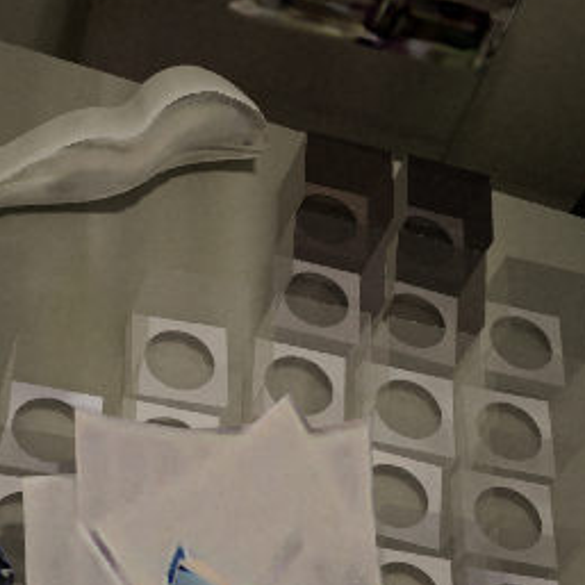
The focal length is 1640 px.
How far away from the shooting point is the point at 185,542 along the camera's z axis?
1291 millimetres

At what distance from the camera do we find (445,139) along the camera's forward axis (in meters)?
2.09

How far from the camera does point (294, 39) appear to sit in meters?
1.98

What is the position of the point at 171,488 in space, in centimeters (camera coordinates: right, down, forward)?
(-9.7, 15.8, 131.8)

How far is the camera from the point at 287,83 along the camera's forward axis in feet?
6.64

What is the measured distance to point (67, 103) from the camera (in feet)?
5.53

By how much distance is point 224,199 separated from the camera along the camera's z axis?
1672 millimetres

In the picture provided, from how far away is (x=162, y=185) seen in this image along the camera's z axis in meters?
1.66

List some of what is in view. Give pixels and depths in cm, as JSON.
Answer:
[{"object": "clear display box", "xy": [192, 390], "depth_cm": 138.9}, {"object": "paper sheet", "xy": [278, 481], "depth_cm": 135.7}]

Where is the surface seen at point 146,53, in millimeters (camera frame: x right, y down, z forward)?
(-176, -286, 1986)

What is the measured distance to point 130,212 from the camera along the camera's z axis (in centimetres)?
162.0
